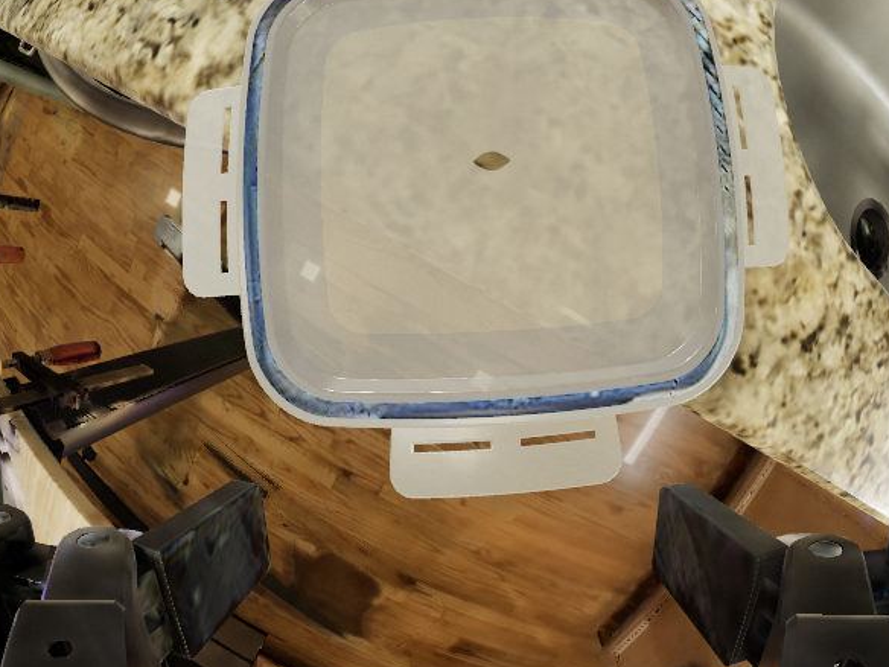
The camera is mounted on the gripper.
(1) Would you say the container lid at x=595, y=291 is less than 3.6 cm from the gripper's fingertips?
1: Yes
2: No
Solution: 2
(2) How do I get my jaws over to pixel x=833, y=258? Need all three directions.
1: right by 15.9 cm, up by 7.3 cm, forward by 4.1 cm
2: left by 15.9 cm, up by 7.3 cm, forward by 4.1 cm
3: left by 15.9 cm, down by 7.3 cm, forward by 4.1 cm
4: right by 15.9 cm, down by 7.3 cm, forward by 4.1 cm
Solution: 1
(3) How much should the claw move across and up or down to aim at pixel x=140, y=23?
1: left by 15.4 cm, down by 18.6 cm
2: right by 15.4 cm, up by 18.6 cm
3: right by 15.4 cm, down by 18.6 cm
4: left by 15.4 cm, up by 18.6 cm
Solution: 4
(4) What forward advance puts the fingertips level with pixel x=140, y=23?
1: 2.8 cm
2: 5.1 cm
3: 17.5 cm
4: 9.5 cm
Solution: 1
